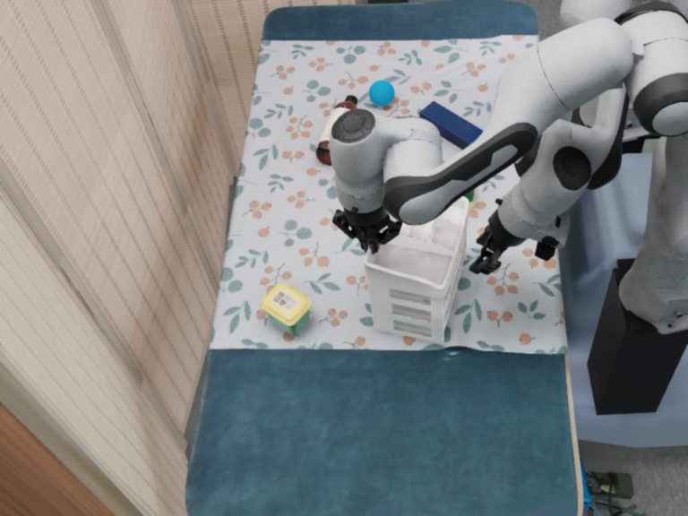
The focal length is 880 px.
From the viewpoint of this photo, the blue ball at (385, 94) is 6.9 feet away.
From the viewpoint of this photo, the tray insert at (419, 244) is 5.5 feet away.
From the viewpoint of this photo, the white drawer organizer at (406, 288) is 5.3 feet away.
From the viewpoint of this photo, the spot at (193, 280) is 8.0 feet away.
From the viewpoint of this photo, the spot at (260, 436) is 5.6 feet away.
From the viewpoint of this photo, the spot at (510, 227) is 4.9 feet away.
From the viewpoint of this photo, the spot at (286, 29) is 7.7 feet away.
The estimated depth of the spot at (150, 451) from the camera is 6.1 feet.
